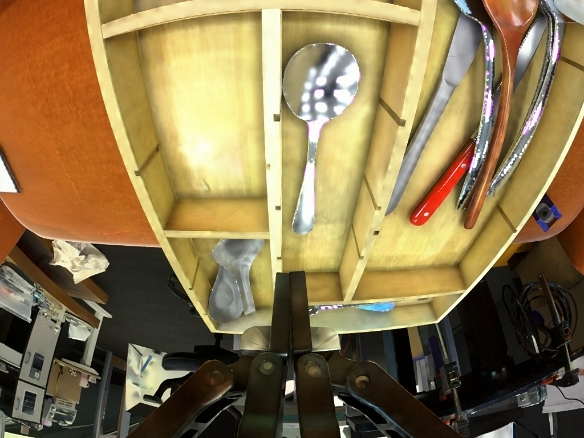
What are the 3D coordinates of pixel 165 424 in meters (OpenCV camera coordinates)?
(-0.044, 0.071, 0.063)

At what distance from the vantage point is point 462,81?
123 mm

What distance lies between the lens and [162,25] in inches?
4.02

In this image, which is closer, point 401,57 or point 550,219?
point 401,57

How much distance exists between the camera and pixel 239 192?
18.6cm

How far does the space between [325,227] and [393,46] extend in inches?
5.72

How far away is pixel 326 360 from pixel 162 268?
4.879 ft

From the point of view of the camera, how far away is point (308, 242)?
0.226 meters

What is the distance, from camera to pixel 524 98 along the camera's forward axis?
123mm

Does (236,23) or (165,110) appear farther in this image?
(165,110)

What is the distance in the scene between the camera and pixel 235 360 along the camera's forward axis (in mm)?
1031

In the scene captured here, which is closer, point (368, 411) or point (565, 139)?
point (368, 411)

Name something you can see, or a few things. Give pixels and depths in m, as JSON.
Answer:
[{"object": "round spoon", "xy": [314, 97], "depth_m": 0.136}, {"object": "brown spoon", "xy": [506, 13], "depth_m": 0.074}, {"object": "red handled utensil", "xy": [465, 159], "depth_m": 0.154}]

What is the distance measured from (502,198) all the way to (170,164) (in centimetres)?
28.3

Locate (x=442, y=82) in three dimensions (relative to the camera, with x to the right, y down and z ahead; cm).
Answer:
(8.9, -8.1, 12.2)

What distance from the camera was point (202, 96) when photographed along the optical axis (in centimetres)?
13.5

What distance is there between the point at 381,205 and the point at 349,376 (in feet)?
0.333

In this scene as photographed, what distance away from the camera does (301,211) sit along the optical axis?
0.196 metres
